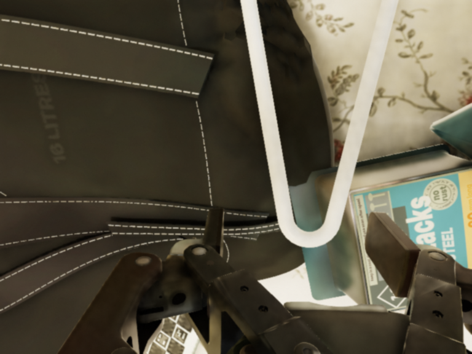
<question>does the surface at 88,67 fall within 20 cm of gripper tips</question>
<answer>yep</answer>
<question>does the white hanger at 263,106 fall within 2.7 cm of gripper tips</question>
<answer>nope</answer>
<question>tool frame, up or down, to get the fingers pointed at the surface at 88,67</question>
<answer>up</answer>
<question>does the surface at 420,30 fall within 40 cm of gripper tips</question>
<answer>yep</answer>
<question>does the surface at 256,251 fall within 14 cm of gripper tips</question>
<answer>yep</answer>
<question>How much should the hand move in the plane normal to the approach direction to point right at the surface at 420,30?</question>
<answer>right: 9.3 cm; up: 9.7 cm</answer>
